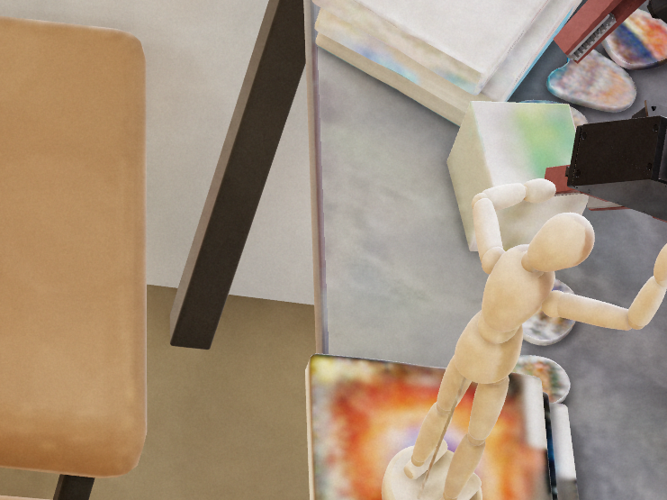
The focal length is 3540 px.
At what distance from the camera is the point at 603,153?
7.778ft

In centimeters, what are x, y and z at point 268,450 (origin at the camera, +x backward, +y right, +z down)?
(-336.5, -6.2, 19.0)

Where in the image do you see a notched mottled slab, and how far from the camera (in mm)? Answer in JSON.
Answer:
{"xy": [613, 86], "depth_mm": 2705}

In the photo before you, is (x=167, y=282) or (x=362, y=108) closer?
(x=362, y=108)

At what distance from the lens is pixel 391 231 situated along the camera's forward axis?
8.447 ft

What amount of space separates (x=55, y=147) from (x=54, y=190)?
0.046 metres

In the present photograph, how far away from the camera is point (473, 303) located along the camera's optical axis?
2.551 m

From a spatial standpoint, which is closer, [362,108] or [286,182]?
[362,108]

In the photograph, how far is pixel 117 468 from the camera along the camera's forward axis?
281.2 cm

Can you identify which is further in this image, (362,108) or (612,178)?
(362,108)

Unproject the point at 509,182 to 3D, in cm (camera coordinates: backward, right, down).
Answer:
(-253.3, 12.5, -4.8)

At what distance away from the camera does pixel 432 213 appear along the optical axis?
2594 mm

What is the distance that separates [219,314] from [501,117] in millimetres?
852

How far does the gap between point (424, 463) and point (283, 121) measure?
84.1 cm

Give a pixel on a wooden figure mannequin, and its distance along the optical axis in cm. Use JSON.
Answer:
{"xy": [415, 477], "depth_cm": 235.4}

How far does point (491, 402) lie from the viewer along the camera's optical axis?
2.240m

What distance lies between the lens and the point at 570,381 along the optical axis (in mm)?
2527

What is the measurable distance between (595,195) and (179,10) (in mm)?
821

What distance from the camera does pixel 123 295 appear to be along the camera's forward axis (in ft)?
9.405
